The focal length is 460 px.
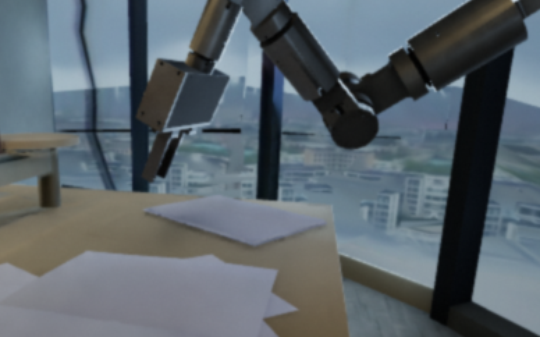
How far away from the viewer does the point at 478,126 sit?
2.05 m

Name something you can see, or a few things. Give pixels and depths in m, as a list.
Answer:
- white paper sheet [217,314]: 0.490 m

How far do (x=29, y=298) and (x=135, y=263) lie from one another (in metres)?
0.16

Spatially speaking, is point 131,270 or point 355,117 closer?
point 131,270

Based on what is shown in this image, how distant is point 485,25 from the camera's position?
0.74m

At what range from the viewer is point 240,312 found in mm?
498

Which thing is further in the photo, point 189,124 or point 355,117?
point 355,117

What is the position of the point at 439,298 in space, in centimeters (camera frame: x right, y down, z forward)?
(76.0, 60.2, 220.5)

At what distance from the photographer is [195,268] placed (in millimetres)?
620

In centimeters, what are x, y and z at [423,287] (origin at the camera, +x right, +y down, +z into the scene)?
(72.8, 58.0, 231.7)

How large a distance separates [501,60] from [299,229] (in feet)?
5.14

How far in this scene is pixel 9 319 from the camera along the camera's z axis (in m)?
0.44

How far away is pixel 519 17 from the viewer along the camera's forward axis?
73.5 centimetres

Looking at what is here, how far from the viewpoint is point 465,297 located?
7.259 feet

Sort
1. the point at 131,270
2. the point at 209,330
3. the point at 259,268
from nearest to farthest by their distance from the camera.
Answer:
the point at 209,330 → the point at 131,270 → the point at 259,268

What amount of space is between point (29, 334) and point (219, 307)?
201 millimetres

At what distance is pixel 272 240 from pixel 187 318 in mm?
325

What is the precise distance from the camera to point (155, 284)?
1.823 ft
